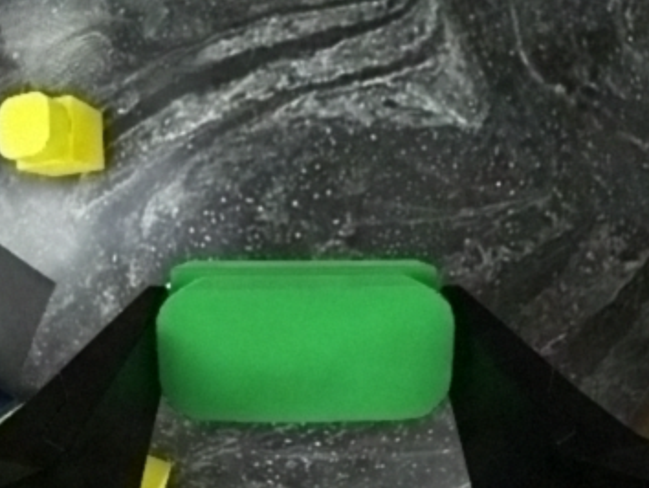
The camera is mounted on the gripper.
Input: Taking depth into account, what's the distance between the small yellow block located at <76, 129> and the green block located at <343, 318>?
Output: 17.4 cm
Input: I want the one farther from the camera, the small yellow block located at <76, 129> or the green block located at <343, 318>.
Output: the small yellow block
